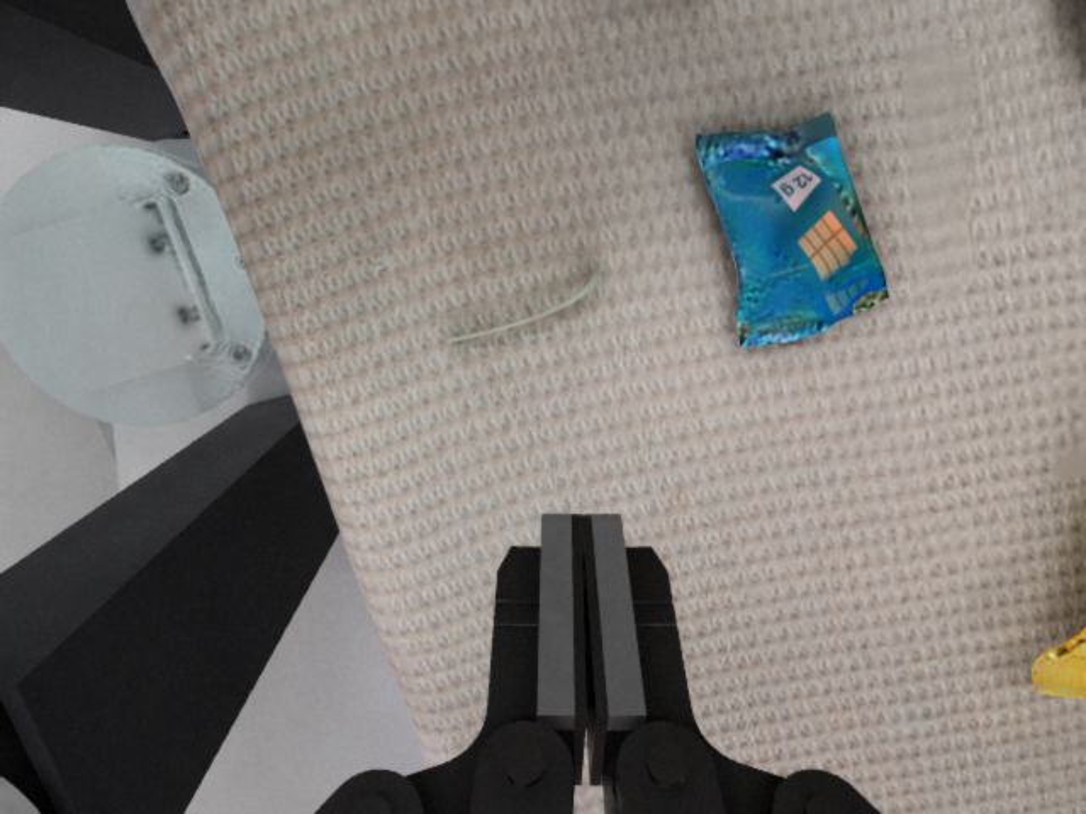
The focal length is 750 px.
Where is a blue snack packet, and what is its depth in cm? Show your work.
Location: (810, 268)
Endpoints: (772, 132), (817, 333)
Apparent size = sqrt((817 - 772)^2 + (333 - 132)^2) = 206 px
Real size: about 8.4 cm
Distance = focal length * real size / apparent size = 750 * 8.4 / 206 = 30.6 cm
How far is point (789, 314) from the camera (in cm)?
31.4
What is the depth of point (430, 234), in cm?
31.0
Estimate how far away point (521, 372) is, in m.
0.326
